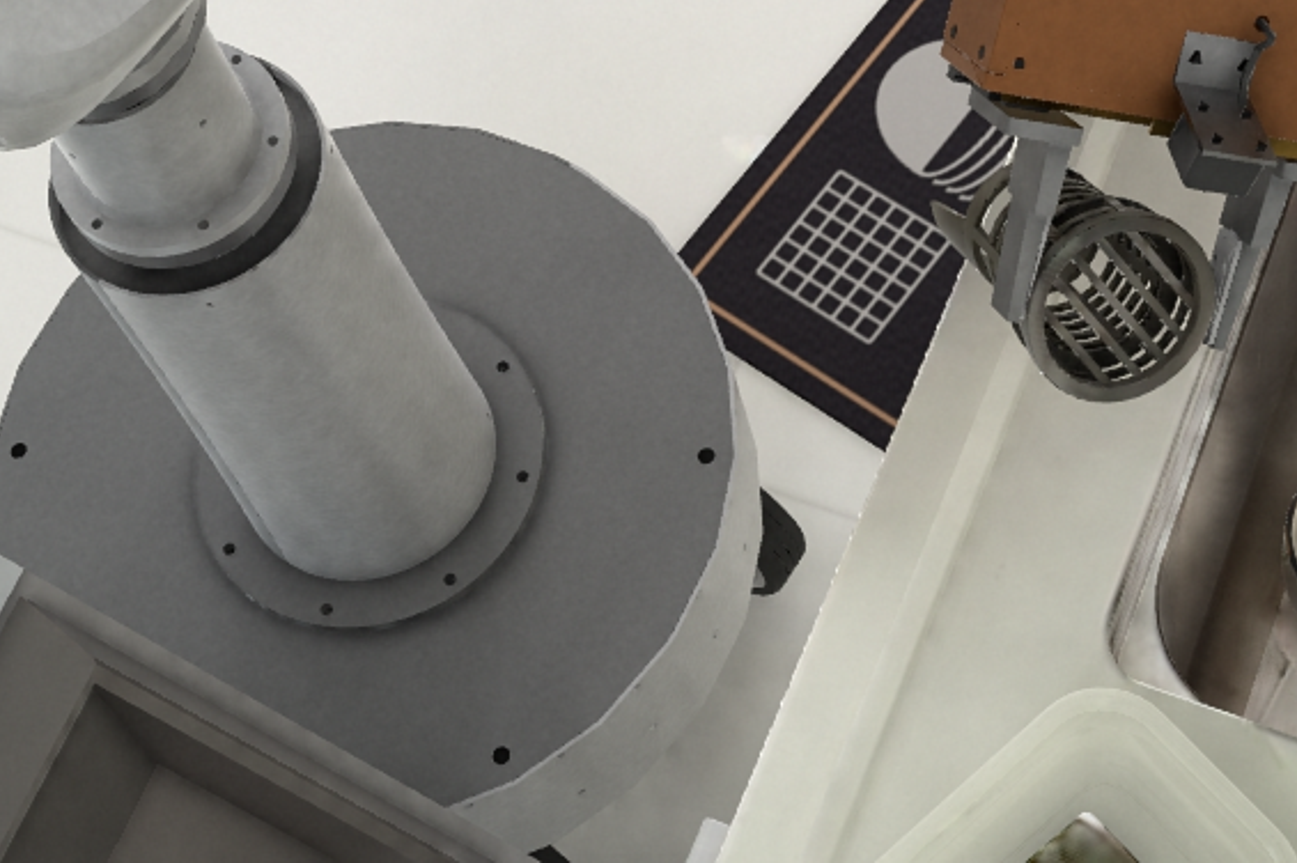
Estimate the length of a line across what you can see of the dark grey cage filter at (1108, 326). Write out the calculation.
Real size ≈ 7.1 cm
Endpoints: (1083, 398), (1151, 209)
Size in the image = √((1151 - 1083)² + (398 - 209)²) = 201 px
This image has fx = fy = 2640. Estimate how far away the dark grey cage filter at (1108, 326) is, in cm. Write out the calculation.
Distance = focal length × real size / size in the image = 2640 × 7.1 / 201 = 93.3 cm
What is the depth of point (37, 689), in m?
1.494
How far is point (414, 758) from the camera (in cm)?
175.1
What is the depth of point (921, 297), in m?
2.252
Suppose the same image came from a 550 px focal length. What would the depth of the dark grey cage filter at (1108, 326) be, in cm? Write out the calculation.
Distance = focal length × real size / size in the image = 550 × 7.1 / 201 = 19.4 cm
